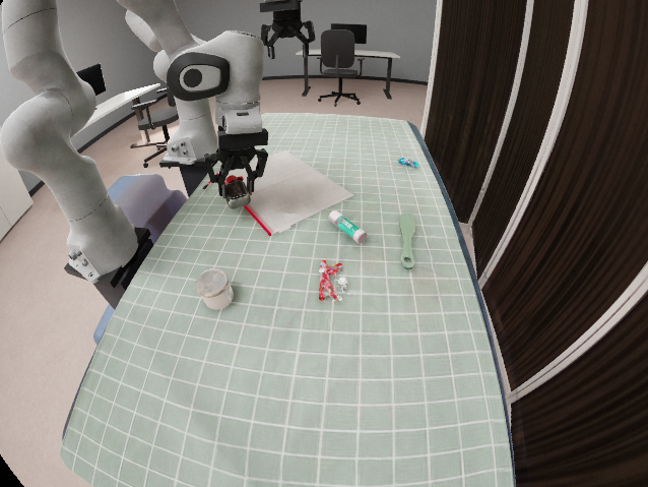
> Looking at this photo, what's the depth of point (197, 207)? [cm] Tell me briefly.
65.8 centimetres, roughly.
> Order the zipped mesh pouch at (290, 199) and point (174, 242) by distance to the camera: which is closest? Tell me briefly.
That's point (174, 242).
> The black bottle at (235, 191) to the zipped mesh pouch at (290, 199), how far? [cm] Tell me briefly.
That's roughly 14.2 centimetres.
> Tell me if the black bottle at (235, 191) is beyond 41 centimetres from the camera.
Yes
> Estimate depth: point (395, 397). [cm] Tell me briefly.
Roughly 33.7 centimetres from the viewpoint.
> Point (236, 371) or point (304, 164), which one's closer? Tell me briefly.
Point (236, 371) is in front.
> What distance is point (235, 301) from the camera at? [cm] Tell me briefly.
I'd say 46.0 centimetres.
